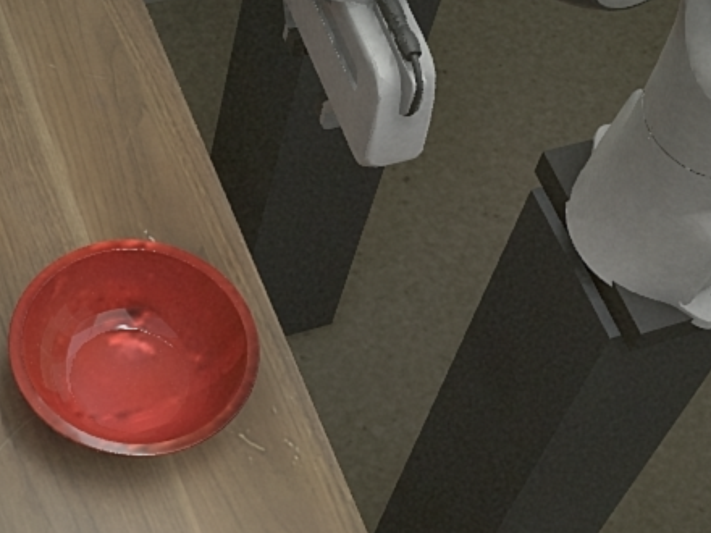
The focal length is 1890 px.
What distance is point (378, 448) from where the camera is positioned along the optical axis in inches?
91.04

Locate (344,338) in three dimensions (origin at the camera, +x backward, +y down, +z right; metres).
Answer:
(-2.388, 0.091, -0.013)

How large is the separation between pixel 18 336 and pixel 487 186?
136.9 cm

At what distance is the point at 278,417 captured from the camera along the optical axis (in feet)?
4.33

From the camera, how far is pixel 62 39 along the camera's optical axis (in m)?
1.46

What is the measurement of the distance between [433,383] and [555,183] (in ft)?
3.11

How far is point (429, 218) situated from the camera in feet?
8.24

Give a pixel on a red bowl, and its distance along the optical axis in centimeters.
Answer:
(113,325), 133.2 centimeters

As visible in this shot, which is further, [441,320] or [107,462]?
[441,320]

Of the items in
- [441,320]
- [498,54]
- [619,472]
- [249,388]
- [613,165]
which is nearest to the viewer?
[249,388]

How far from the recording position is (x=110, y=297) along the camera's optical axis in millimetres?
1329

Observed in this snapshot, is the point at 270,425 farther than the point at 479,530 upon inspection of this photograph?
No

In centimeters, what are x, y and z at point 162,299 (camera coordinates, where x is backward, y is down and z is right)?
(-133.4, 2.3, -13.6)

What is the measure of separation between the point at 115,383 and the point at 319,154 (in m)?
0.76

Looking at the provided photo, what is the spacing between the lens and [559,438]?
5.098 ft

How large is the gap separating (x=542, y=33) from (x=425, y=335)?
0.56m

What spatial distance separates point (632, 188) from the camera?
1352 mm

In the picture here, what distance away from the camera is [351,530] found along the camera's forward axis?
1.28 meters
